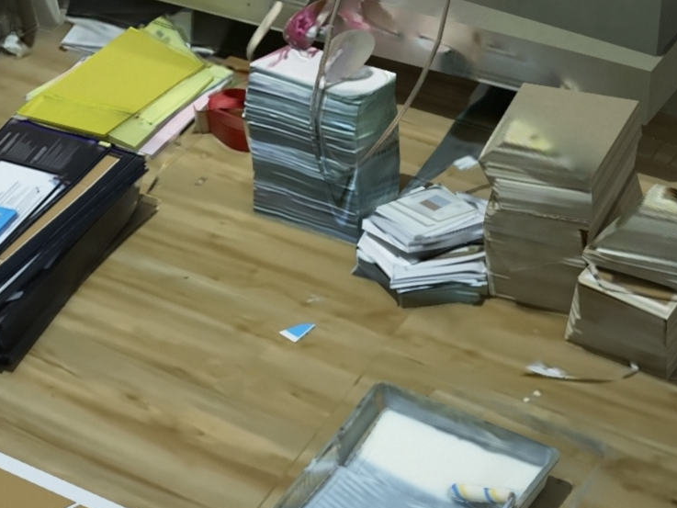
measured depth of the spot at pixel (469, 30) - 2.39 metres
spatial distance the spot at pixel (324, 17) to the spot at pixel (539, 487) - 0.90 metres
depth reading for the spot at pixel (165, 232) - 2.39 metres
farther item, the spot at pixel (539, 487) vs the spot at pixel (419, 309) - The spot at pixel (419, 309)
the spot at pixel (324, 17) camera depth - 2.31 metres
